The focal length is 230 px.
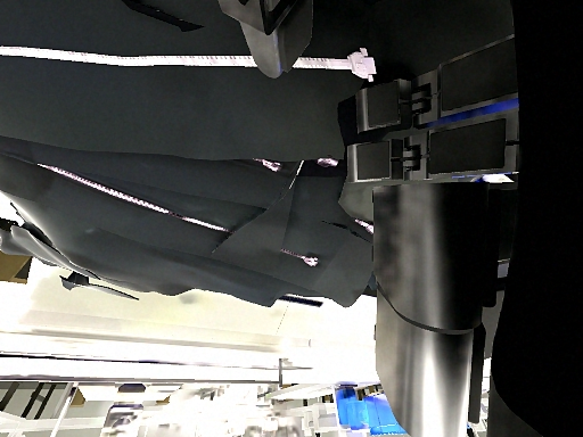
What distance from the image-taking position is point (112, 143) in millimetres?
151

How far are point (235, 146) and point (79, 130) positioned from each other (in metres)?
0.096

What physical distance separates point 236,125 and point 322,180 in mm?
87

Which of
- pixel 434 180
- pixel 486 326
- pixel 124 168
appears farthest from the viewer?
pixel 434 180

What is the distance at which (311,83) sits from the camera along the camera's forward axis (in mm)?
148

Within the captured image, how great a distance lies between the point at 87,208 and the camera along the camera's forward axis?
21.5 centimetres

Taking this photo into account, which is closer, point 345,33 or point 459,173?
point 459,173

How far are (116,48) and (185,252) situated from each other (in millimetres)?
184

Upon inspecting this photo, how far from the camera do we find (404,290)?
0.039m

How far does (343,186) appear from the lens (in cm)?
21.4

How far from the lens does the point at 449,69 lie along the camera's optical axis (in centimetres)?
10.5

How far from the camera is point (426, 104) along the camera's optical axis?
12.1 centimetres

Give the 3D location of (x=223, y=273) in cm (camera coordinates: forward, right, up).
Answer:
(27.9, -8.3, -6.7)

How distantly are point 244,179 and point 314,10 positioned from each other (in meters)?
0.115

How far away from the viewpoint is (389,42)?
0.512 ft

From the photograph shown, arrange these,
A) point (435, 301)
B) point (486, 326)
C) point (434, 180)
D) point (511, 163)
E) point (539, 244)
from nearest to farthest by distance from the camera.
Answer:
point (539, 244)
point (435, 301)
point (486, 326)
point (511, 163)
point (434, 180)

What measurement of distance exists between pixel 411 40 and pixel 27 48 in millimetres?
227

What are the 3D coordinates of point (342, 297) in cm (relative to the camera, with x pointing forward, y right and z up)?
(32.9, 7.3, -11.4)

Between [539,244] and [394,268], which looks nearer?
[539,244]

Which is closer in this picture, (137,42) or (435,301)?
(435,301)

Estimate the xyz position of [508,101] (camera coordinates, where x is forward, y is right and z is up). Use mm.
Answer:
(97, 92, 49)

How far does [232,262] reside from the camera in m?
0.266

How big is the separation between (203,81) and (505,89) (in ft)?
0.486
